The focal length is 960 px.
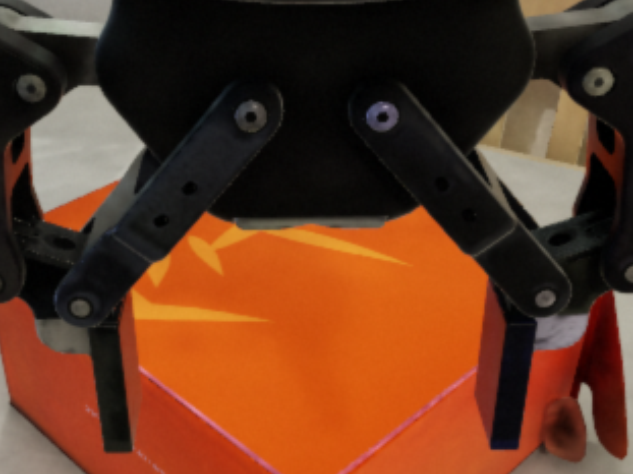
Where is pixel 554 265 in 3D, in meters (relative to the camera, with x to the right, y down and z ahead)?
(0.050, 0.006, 0.204)

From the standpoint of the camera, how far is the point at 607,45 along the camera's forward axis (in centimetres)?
18.1

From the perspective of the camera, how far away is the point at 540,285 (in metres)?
0.205

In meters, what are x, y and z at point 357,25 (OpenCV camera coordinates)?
(0.007, -0.039, 0.179)

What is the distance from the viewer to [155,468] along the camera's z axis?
0.388 metres

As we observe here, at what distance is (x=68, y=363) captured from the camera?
0.412 m

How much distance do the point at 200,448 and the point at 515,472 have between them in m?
0.180

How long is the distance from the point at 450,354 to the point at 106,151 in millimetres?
415

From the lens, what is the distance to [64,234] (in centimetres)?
21.4

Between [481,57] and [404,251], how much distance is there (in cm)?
25.8

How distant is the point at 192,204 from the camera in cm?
18.7

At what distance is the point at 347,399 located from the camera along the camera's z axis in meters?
0.355

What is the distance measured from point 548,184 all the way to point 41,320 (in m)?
0.542

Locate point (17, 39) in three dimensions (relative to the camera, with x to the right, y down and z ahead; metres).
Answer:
(-0.056, -0.037, 0.179)

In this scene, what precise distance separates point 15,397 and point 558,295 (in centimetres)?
34.7

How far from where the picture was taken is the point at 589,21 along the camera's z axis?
0.618 feet

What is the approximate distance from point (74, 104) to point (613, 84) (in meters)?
0.654

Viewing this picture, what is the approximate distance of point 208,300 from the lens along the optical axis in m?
0.403
